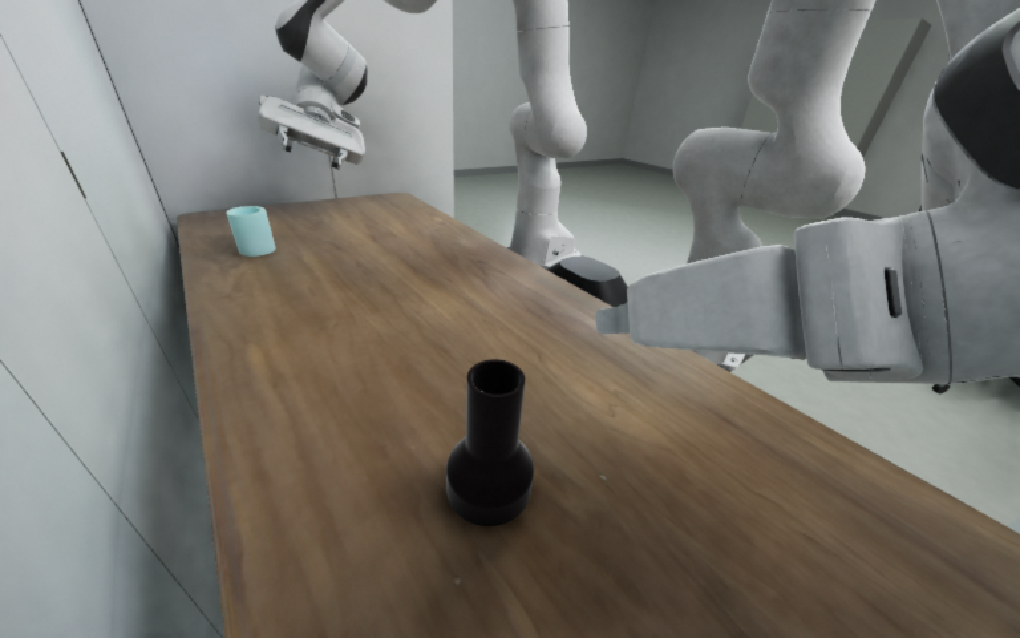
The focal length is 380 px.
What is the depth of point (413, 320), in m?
0.594
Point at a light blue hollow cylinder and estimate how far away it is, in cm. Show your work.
Location: (253, 234)
Opposite edges: (244, 206), (258, 255)
Size in the image = √((258 - 244)² + (255 - 206)²) = 51 px
True size ≈ 10.0 cm
Distance from the camera = focal length × true size / size in the image = 380 × 10.0 / 51 = 74.5 cm
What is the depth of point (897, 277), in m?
0.166
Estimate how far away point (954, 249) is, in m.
0.165
